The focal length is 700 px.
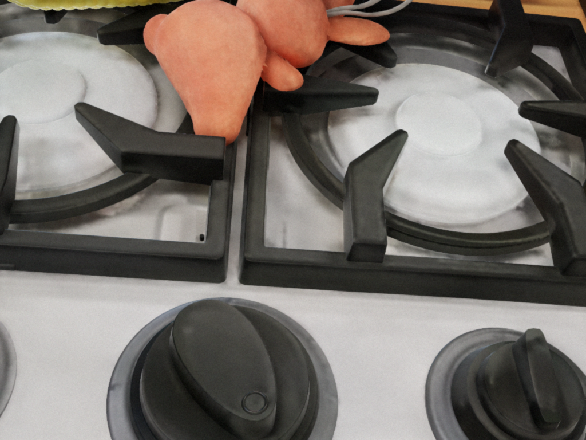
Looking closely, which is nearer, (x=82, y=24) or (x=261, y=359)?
(x=261, y=359)

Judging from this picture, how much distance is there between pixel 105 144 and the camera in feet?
0.708

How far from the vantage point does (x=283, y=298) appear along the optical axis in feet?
0.682

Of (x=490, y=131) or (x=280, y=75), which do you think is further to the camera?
(x=490, y=131)

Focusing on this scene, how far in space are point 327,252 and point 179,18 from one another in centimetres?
8.8

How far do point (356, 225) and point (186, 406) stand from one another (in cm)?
7.0

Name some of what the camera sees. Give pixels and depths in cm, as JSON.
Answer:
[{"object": "pink orange plushy", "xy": [214, 66], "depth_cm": 21.7}]

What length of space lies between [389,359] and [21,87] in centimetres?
15.1

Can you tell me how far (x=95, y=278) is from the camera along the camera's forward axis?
8.09 inches

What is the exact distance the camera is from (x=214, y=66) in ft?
0.712

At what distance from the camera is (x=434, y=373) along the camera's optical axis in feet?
0.643

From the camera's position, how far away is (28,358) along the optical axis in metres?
0.188

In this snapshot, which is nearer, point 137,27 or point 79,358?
point 79,358

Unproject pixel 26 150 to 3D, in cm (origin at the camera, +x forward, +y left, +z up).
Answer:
(22.4, 8.5, 2.2)

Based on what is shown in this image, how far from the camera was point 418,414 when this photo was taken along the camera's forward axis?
0.622ft

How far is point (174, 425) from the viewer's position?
168 millimetres

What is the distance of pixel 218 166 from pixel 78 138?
2.00 inches

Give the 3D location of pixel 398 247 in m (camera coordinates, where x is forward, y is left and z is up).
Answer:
(0.225, -0.034, -0.009)
